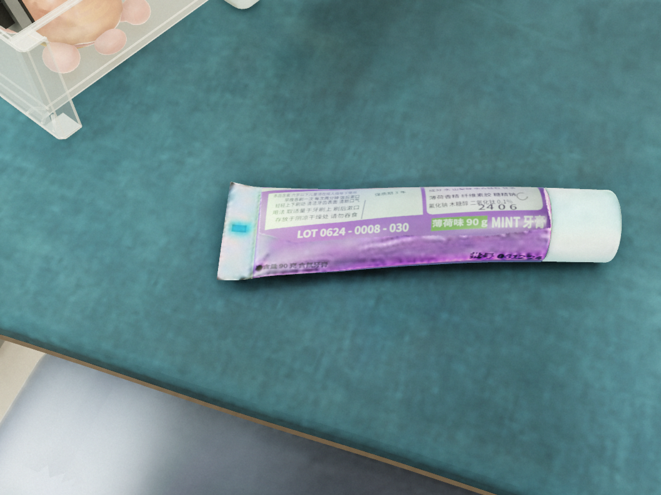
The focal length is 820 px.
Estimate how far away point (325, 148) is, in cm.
38.6
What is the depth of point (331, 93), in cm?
40.5
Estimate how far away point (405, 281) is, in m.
0.351
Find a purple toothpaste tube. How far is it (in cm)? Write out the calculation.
Position in the image: (313, 246)
Opposite edges: (223, 230), (550, 236)
Size in pixels = sqrt((550 - 223)**2 + (236 - 230)**2) = 327 px
Physical size ~ 13.7 cm
Distance from the camera = focal length * physical size / size in pixels = 820 * 13.7 / 327 = 34.4 cm
